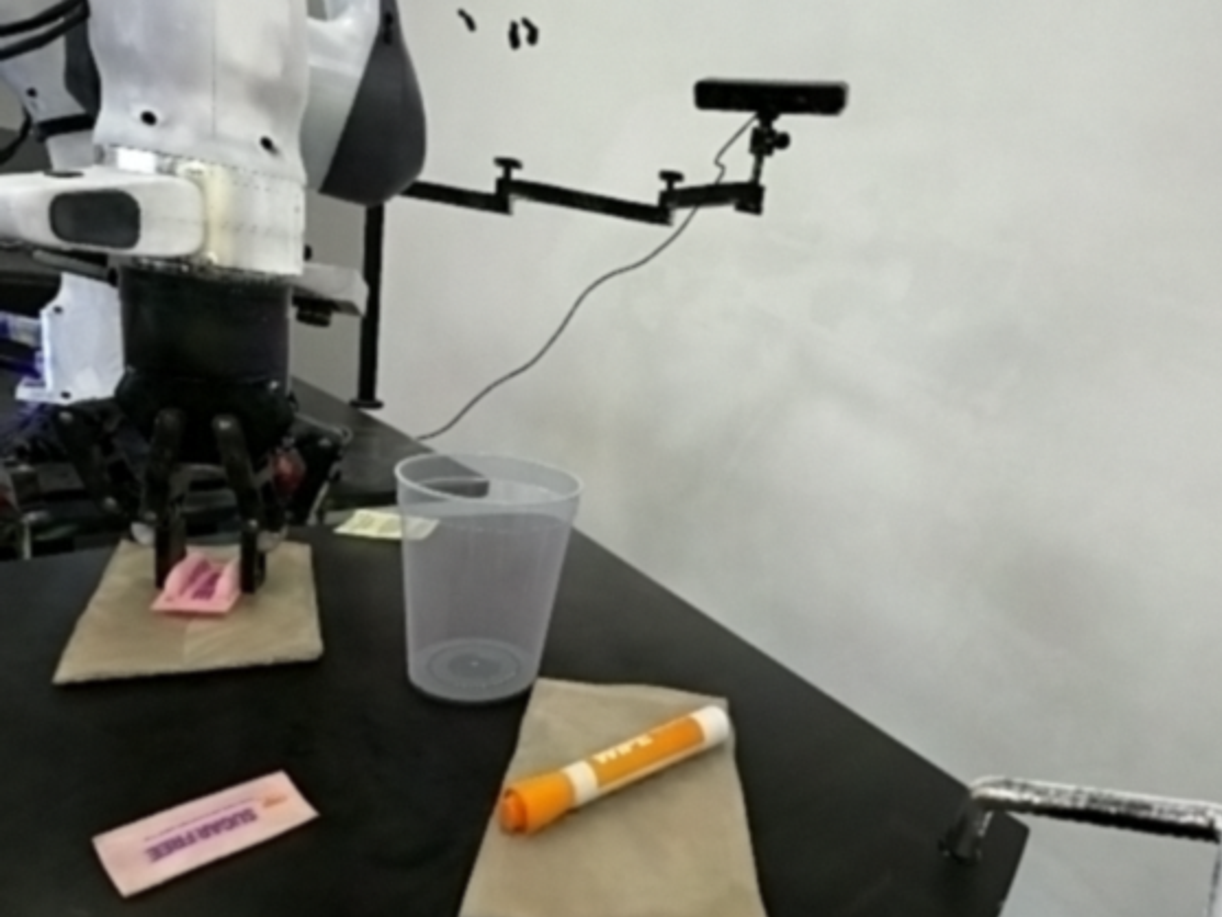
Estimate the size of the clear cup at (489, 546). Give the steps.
True size ~ 13.6 cm
Edges: (489, 454), (489, 704)
Size in the image = 704 - 454 = 250 px
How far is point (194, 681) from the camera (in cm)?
35.2
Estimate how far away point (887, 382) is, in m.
1.134
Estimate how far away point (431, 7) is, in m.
1.883
